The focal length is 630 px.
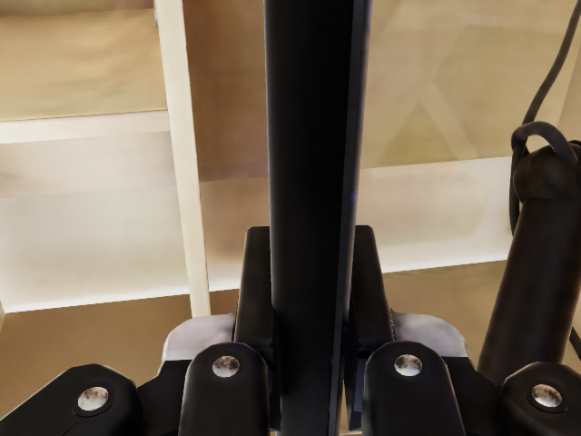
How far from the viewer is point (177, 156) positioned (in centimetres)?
47.8

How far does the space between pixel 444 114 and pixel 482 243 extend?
27.9cm

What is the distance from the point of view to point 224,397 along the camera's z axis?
0.089 m

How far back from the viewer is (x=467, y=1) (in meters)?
0.685

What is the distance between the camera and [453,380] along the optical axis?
0.098 metres

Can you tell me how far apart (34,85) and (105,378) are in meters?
0.450

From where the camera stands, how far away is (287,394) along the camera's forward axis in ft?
0.392

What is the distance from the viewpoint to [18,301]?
876mm

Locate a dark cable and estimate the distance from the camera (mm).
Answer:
(572, 24), 445 mm

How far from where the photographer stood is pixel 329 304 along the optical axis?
10.3 cm

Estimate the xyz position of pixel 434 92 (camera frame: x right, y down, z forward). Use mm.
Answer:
(169, -147, 744)

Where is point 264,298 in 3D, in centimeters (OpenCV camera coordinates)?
(-0.5, 1.4, 11.1)

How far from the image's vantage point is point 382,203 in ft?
2.910

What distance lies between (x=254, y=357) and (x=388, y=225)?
830 mm

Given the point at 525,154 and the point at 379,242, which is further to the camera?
the point at 379,242

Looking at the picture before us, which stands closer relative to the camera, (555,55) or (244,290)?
(244,290)

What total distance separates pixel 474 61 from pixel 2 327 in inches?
26.89

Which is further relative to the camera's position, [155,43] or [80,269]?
[80,269]
